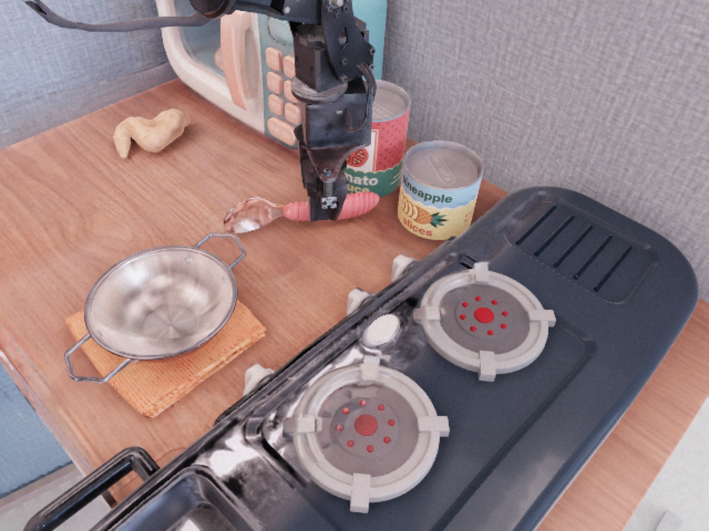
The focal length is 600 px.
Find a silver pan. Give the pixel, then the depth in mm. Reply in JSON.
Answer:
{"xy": [122, 304], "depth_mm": 419}

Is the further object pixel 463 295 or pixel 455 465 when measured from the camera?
pixel 463 295

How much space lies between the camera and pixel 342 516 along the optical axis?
30.0cm

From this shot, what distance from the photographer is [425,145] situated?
503 millimetres

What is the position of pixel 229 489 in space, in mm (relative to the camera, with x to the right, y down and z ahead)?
(-63, 114, 303)

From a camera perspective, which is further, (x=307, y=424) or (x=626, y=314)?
(x=626, y=314)

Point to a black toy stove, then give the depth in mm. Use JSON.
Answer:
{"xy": [517, 322], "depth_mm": 384}

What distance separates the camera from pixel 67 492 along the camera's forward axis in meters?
0.30

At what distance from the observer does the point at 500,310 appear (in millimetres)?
389

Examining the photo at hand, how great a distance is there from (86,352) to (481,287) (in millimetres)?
271

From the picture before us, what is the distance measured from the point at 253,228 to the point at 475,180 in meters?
0.19

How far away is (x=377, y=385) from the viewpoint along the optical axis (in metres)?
0.35

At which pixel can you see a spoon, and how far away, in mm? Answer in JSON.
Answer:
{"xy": [257, 217], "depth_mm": 497}

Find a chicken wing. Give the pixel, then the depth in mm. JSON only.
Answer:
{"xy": [167, 132], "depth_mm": 564}

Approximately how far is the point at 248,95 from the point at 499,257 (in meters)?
0.29

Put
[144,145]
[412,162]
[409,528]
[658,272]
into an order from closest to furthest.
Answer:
[409,528] → [658,272] → [412,162] → [144,145]

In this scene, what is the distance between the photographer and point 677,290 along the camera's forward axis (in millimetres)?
409

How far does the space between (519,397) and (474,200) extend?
0.19 m

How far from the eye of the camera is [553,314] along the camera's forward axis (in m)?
0.39

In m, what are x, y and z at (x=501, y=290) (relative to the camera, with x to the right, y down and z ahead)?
(0.099, 0.017, 0.403)

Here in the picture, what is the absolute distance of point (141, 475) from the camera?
0.31 meters
